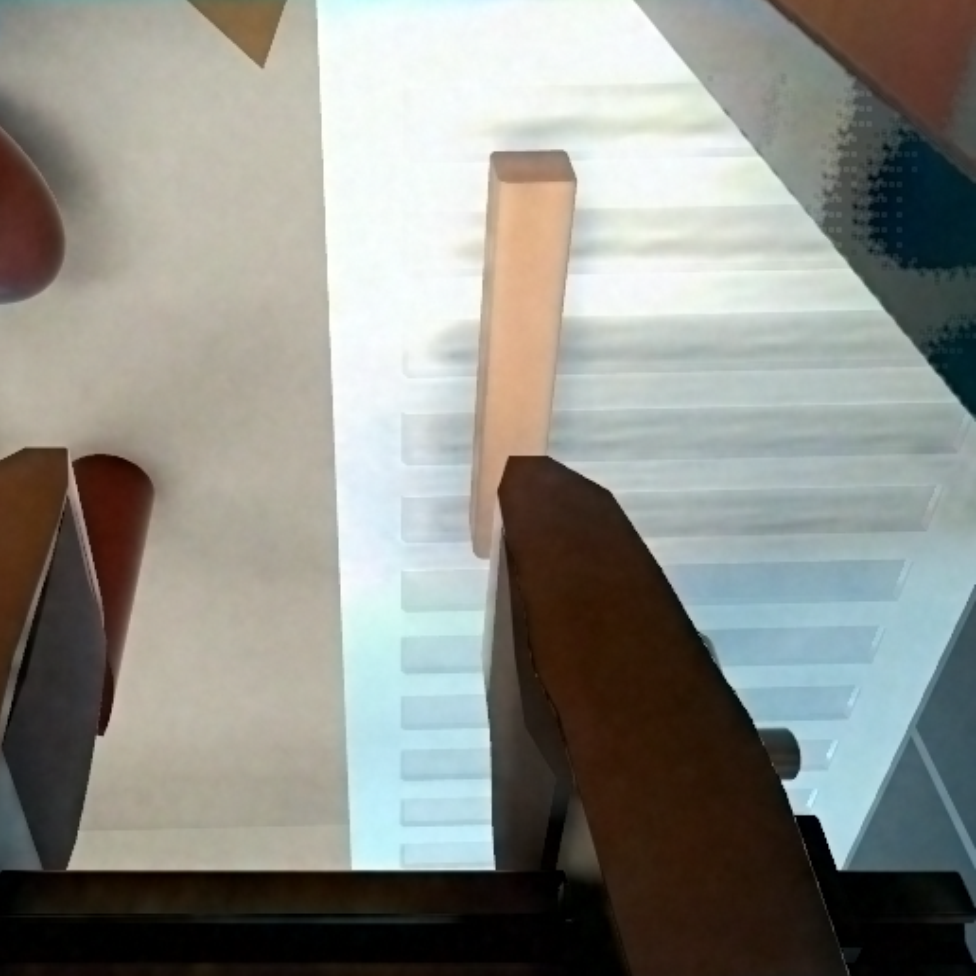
**Question:** I need the approach-axis distance from the fingertips to the thin light wooden stick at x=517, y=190.
**Answer:** About 4.5 centimeters.

**Question:** Left or right of the gripper: the thin light wooden stick?
**Answer:** Right.

